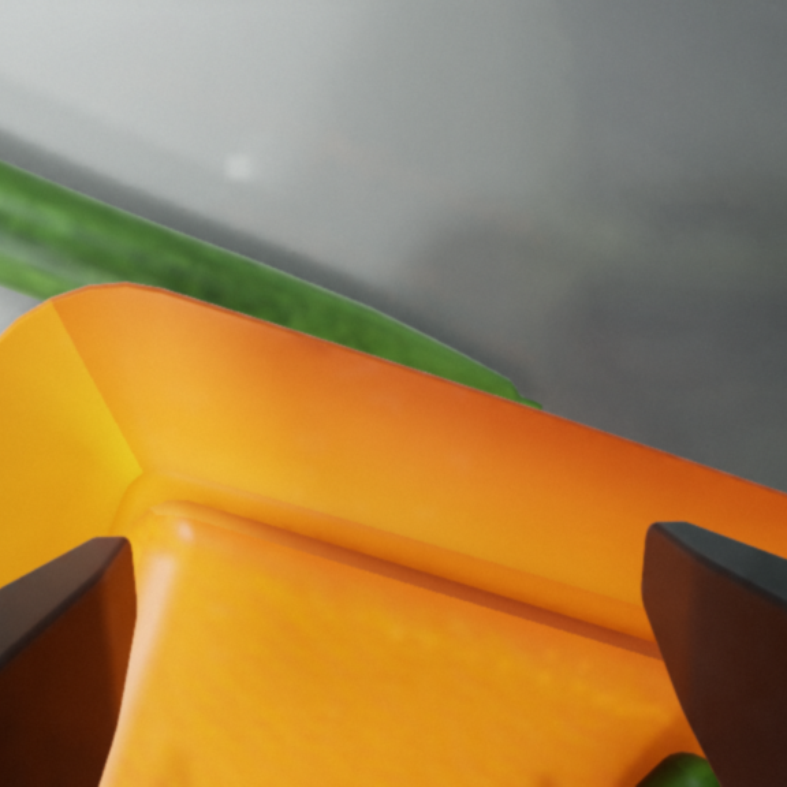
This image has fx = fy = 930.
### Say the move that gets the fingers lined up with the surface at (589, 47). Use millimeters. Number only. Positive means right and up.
[+73, +67]

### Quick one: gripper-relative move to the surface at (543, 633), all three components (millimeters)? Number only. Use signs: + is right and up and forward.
[+34, -42, +53]

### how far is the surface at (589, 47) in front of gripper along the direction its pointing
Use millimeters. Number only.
195

